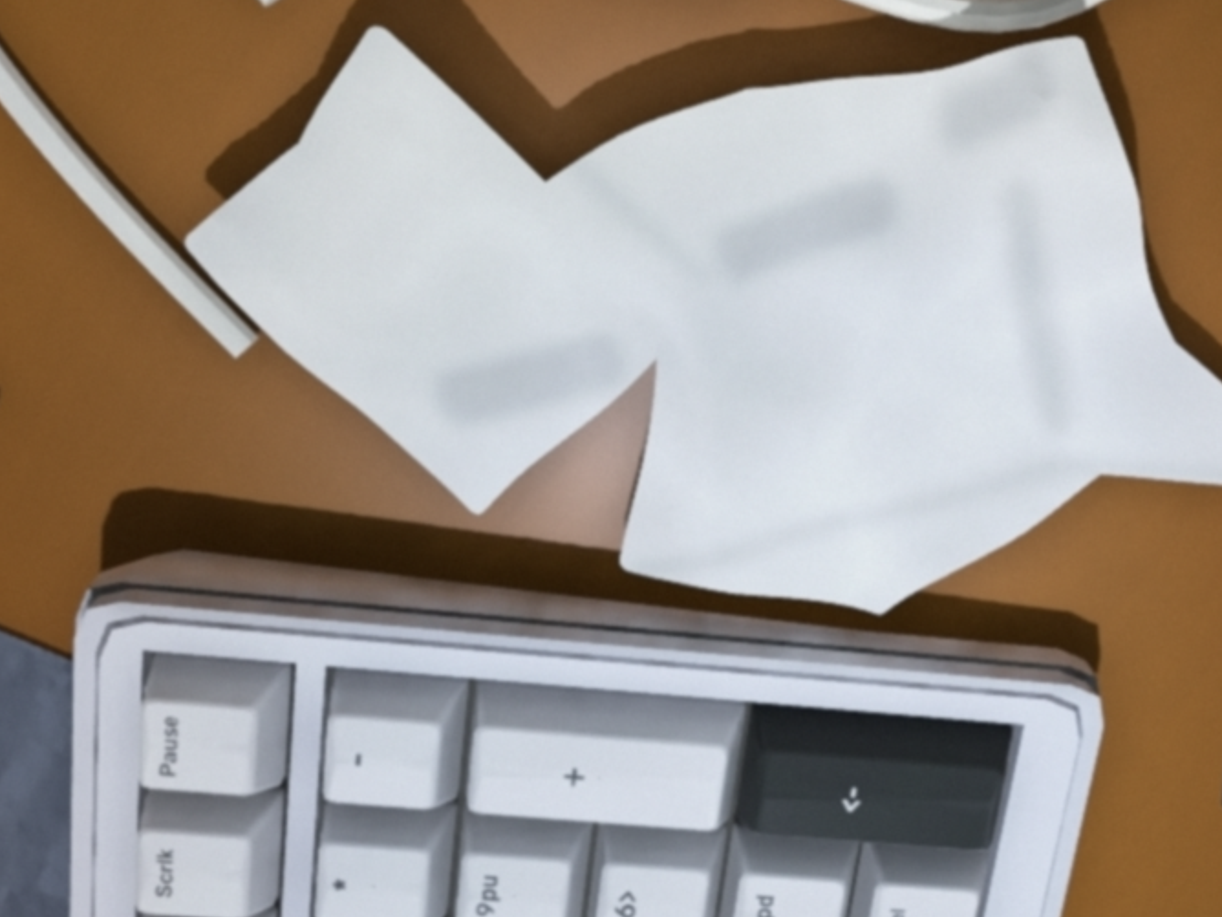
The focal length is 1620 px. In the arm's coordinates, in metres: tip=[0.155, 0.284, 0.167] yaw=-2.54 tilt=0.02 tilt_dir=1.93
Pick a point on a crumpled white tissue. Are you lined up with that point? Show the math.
Crumpled white tissue: at (917, 304)
Spot straight below the gripper: (626, 234)
Gap right in the picture: about 0.040 m
Gap up in the picture: about -0.012 m
Picture right, in the arm's axes = (cos(yaw), sin(yaw)) = (cos(-2.54), sin(-2.54)) = (-0.824, -0.566)
Picture up, in the arm's axes = (-sin(yaw), cos(yaw)) = (0.566, -0.824)
Move = gap right * picture right + gap up * picture up = 0.040 * (-0.824, -0.566) + (-0.012) * (0.566, -0.824) = (-0.040, -0.013) m
Target = tip + move = (0.155, 0.284) + (-0.040, -0.013) = (0.115, 0.271) m
Distance to move = sqrt((-0.040)^2 + (-0.013)^2) = 0.042 m
Lined up (within 0.02 m)? 0.042 >= 0.02, so no
